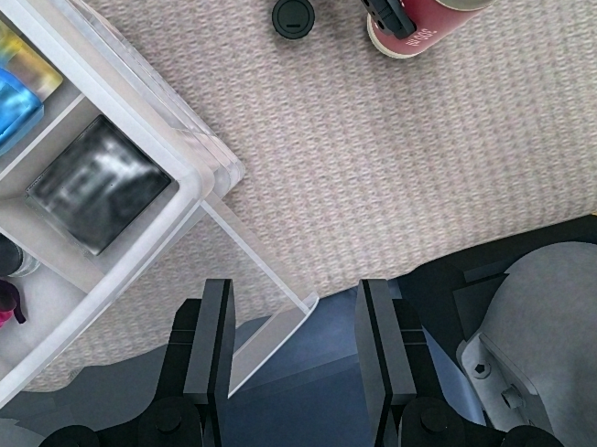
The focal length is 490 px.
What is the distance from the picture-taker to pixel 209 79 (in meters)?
0.377

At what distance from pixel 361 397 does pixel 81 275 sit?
1.267 feet

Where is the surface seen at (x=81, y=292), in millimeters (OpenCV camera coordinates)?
(-92, 29, 206)

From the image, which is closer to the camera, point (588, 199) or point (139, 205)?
point (139, 205)

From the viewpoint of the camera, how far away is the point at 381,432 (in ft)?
0.375

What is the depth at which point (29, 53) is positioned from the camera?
0.571 ft

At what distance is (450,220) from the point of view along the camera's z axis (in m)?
0.403

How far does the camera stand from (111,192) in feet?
0.627

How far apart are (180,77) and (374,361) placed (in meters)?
0.316

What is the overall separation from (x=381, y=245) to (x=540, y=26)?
209 millimetres

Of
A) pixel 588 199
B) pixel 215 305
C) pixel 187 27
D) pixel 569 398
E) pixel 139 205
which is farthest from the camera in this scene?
pixel 588 199

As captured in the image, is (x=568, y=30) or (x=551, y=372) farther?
(x=568, y=30)

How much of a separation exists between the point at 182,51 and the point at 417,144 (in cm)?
19.7

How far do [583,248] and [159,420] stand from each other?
0.396 metres

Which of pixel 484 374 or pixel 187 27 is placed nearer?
pixel 187 27

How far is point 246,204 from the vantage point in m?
0.393

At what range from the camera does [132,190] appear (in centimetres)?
19.1

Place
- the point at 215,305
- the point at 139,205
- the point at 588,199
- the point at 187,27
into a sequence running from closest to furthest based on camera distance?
the point at 215,305 < the point at 139,205 < the point at 187,27 < the point at 588,199

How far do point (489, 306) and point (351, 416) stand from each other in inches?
6.85

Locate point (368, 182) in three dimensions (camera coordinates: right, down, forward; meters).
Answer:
(0.056, -0.033, 0.396)

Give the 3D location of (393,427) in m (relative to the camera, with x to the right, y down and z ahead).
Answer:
(0.020, 0.043, 0.105)

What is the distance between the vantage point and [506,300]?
0.394 metres

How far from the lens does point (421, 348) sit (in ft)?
0.392
